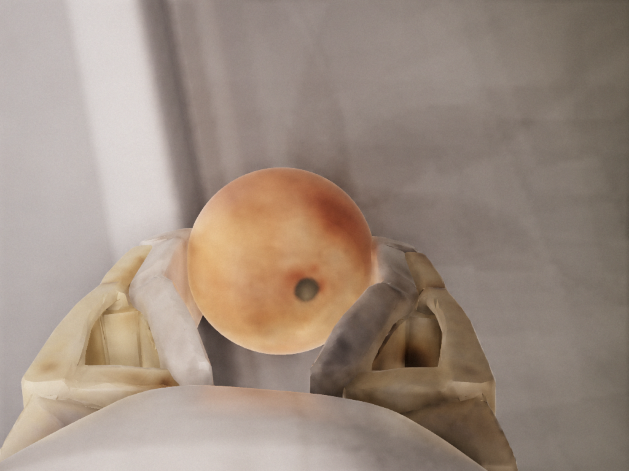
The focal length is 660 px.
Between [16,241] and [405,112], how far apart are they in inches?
5.81

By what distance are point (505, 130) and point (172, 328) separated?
0.506ft

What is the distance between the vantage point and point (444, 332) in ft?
0.44

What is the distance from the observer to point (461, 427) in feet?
0.38

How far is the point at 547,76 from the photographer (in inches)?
9.38

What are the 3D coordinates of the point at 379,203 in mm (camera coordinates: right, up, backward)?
(23, 11, -239)

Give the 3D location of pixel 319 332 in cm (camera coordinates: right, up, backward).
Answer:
(0.1, -2.6, -18.1)

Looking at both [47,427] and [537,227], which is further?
[537,227]

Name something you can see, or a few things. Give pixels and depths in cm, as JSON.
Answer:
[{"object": "orange", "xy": [252, 287], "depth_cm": 17.1}]

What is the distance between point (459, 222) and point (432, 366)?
90 millimetres

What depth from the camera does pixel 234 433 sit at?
8.2 cm

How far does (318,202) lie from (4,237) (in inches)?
5.09

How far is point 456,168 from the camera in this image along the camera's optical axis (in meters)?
0.24

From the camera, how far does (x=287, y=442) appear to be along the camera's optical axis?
0.262ft

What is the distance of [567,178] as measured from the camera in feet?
0.78

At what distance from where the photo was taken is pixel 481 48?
23.8 centimetres

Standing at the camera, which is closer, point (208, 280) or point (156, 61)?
point (208, 280)
